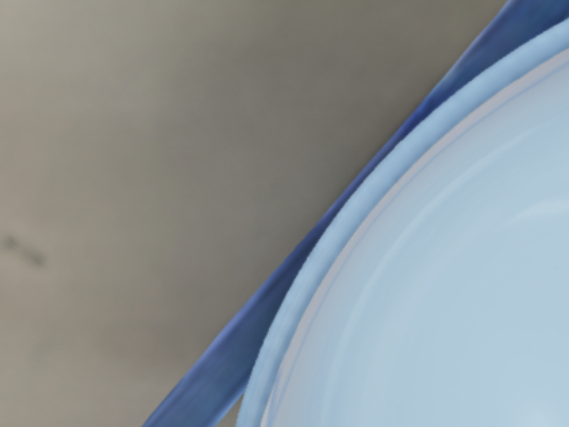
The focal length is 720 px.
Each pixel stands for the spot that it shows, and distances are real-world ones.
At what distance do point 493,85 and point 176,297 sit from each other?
80 millimetres

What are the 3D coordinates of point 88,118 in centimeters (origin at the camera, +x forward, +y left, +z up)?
(13.1, 3.6, 1.8)

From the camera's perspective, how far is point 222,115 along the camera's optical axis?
0.13 metres

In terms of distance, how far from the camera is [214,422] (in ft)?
0.46

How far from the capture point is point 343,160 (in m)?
0.13

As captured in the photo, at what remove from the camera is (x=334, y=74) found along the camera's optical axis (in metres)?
0.13

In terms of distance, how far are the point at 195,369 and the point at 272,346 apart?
65 millimetres

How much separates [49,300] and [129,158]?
31 millimetres

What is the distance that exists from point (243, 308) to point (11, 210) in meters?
0.05

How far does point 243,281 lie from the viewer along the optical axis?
13.6cm

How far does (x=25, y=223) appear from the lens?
13.3 centimetres

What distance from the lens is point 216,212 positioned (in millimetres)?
134

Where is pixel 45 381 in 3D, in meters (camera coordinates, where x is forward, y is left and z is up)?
(0.137, 0.047, -0.033)

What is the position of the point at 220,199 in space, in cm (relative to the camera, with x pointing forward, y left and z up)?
(13.4, 1.2, 0.3)

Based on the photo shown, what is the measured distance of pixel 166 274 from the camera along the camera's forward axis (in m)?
0.14

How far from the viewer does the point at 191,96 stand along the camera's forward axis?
0.430ft

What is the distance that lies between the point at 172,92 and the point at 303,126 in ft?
0.08

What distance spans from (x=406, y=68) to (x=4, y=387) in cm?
9.7
